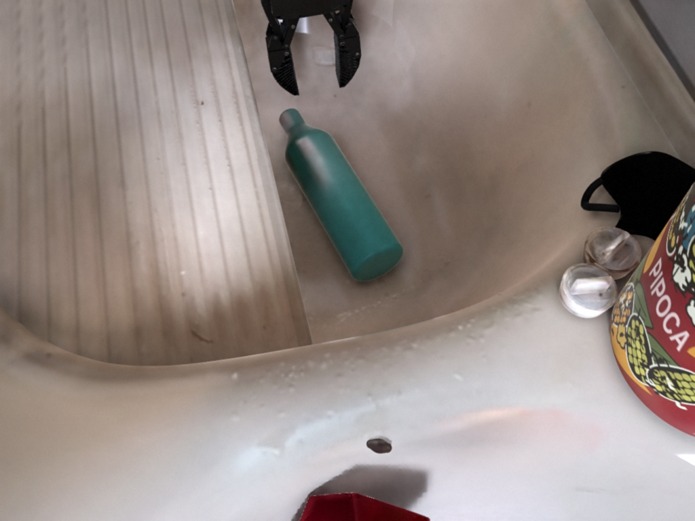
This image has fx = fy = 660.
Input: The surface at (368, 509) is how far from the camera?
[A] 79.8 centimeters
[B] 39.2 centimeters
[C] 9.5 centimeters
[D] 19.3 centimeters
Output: [B] 39.2 centimeters
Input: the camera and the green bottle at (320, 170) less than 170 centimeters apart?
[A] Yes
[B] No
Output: [A] Yes
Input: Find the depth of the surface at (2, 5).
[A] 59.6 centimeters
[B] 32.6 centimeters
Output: [A] 59.6 centimeters
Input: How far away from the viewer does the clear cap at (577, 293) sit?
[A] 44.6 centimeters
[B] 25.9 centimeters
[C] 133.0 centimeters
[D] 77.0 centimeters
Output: [A] 44.6 centimeters
